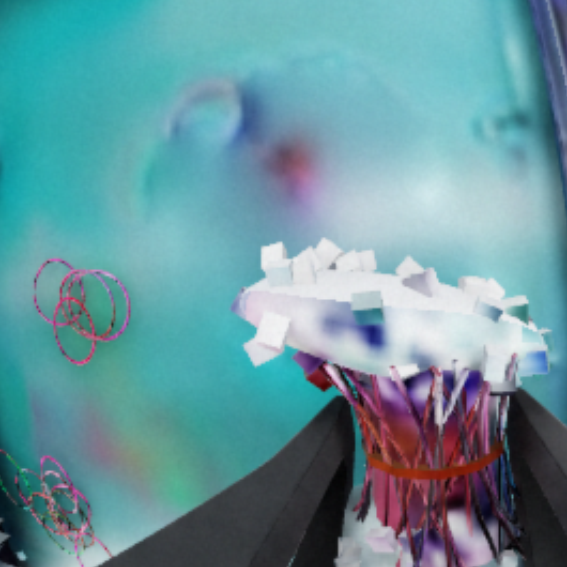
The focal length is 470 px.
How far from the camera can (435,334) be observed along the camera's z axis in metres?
0.070

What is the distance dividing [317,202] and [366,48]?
2.50 inches

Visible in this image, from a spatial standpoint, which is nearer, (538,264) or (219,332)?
(538,264)

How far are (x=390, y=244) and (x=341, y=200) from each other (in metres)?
0.025

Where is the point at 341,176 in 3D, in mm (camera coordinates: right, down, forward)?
(21, -40, 172)

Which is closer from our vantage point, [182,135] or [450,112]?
[450,112]

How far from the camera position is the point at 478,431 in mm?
75

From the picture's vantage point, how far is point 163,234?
0.638ft

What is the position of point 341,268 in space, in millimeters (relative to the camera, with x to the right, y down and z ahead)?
(11, -3, 89)

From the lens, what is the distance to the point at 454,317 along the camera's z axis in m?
0.071

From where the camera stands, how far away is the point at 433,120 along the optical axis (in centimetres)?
16.0

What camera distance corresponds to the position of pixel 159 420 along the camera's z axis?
0.203 metres

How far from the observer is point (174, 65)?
0.189 m

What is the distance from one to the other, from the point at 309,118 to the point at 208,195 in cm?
5.0

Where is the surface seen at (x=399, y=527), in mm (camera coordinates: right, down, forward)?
(19, 48, 81)

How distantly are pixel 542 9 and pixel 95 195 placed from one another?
0.657 feet

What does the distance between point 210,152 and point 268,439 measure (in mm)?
117

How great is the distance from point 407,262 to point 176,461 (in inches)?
6.10

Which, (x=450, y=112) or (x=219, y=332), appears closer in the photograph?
(x=450, y=112)

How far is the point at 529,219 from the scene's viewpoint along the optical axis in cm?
15.3

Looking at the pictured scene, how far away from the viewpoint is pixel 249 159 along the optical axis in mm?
181
